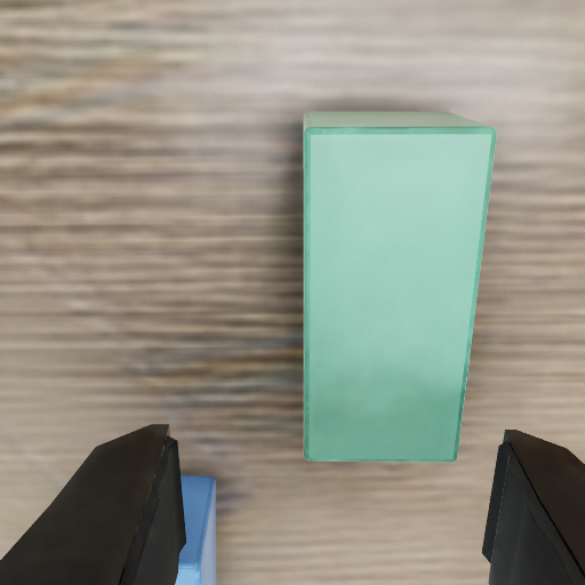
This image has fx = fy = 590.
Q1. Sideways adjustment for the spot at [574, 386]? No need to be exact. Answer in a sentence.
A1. The left/right displacement of the spot at [574, 386] relative to the tool tip is 0.06 m to the right.

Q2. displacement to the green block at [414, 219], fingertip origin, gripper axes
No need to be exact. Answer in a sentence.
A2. Measured from the fingertips in the gripper frame, the green block at [414, 219] lies 0.01 m to the right, 0.04 m up and 0.01 m forward.

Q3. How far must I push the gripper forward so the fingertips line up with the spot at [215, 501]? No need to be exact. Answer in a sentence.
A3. The approach depth from the fingertips to the spot at [215, 501] is about 0.04 m.

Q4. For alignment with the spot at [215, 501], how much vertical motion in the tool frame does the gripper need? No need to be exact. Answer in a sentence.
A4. In the wrist camera image, the vertical offset of the spot at [215, 501] from the gripper's pointing line is 0.04 m down.

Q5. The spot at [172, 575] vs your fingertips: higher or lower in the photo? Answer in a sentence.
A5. The spot at [172, 575] is lower in the photo.

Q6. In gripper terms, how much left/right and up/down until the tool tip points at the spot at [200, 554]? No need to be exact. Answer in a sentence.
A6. For a straight-on approach to the spot at [200, 554], shift the end effector 0.03 m to the left and 0.03 m down.

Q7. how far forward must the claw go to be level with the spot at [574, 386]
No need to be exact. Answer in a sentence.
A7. Ignoring sideways offset, the spot at [574, 386] is ahead of the fingertips along the gripper's pointing direction by 0.04 m.

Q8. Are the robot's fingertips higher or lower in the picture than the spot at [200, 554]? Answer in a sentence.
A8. In the picture, the robot's fingertips appear higher than the spot at [200, 554].

